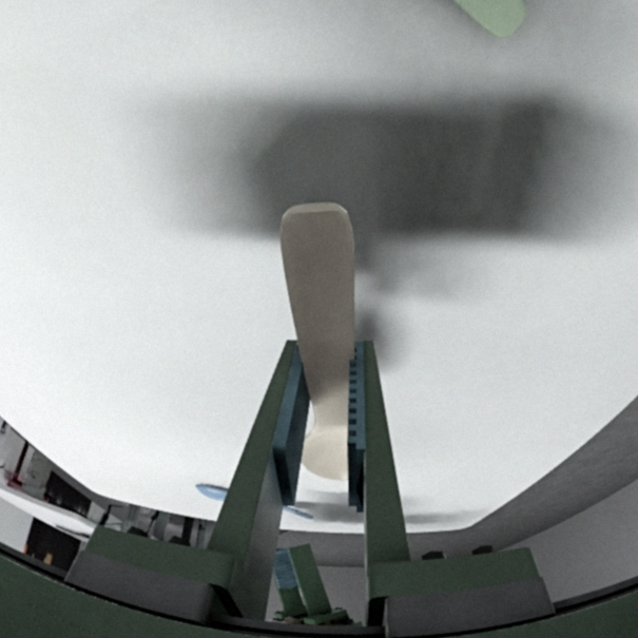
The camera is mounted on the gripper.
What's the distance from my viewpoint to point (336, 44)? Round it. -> 4 inches from the camera.
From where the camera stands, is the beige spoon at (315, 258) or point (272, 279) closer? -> The beige spoon at (315, 258) is nearer.
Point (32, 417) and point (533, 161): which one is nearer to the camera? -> Point (533, 161) is nearer.
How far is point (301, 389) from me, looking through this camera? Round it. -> About 5 inches.
